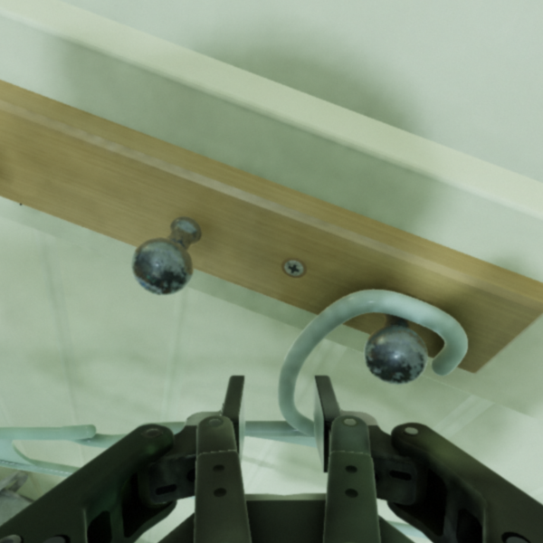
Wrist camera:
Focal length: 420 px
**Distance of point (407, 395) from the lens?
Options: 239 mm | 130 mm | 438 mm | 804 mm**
239 mm

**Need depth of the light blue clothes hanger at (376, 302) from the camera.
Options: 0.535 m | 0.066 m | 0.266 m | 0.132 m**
0.132 m

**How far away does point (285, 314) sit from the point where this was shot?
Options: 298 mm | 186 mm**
186 mm

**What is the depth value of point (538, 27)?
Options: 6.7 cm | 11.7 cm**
11.7 cm

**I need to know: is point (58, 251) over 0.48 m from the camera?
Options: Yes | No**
No

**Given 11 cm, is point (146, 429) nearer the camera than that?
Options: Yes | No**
No

